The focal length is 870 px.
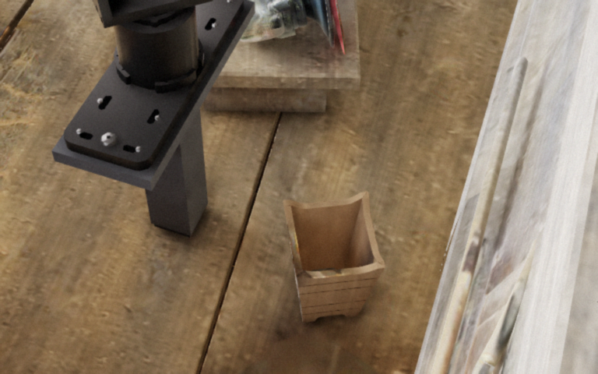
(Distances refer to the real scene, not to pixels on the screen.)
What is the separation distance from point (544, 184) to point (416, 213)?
0.31m

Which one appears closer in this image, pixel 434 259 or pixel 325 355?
pixel 325 355

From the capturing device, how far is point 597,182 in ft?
0.95

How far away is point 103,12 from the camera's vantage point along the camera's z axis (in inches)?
23.90

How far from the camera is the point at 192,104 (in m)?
0.67

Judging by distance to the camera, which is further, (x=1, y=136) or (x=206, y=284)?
(x=1, y=136)

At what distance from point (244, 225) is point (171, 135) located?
23.3 centimetres

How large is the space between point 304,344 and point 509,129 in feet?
0.89

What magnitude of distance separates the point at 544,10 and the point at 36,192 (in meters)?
0.52

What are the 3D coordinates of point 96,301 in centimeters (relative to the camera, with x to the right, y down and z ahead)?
(-18.7, 10.5, 79.9)

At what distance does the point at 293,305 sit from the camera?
0.80 metres

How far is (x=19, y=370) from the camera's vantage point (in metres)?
0.76

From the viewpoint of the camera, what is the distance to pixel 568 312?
0.26 meters

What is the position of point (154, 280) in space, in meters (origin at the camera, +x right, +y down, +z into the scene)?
(-0.136, 0.087, 0.813)

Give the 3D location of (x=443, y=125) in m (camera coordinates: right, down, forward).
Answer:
(0.155, -0.066, 0.930)

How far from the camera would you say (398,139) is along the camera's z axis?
3.011ft

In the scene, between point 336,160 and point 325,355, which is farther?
point 336,160

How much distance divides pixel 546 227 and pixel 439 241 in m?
0.49

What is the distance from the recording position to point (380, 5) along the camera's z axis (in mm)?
1027

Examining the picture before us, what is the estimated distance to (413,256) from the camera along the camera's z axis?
837mm

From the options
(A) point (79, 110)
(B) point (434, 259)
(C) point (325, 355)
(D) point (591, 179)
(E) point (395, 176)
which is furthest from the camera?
(E) point (395, 176)

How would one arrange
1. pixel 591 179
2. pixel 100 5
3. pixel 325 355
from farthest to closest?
pixel 325 355
pixel 100 5
pixel 591 179

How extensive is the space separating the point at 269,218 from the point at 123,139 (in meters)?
0.25
